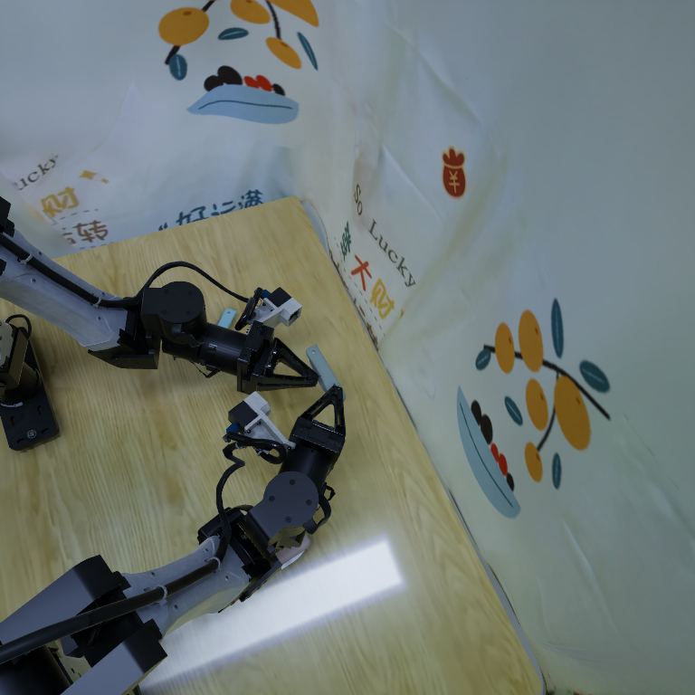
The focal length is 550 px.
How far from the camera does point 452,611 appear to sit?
2.572ft

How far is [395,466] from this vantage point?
86.7 centimetres

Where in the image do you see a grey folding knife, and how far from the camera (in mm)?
(326, 377), 736 mm

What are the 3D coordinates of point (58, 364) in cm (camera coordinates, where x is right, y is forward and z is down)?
(-47.4, 89.7, 2.7)

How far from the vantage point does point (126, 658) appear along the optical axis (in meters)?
0.372

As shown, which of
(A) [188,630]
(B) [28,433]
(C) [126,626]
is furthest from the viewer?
(B) [28,433]

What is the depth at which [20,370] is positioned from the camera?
0.760 metres

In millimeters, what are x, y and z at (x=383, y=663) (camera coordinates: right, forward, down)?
(49, 750, 433)

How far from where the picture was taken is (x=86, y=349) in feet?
2.990

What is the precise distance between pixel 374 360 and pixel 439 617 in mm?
406

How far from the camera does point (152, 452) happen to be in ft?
2.781

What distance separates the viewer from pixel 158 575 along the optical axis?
0.457 meters

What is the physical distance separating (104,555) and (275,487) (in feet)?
1.254

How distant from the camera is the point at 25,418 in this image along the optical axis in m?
0.830

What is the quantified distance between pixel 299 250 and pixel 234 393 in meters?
0.303

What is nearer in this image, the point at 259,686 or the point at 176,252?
the point at 259,686

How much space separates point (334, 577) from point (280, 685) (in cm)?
15.1

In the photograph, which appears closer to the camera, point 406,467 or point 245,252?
point 406,467
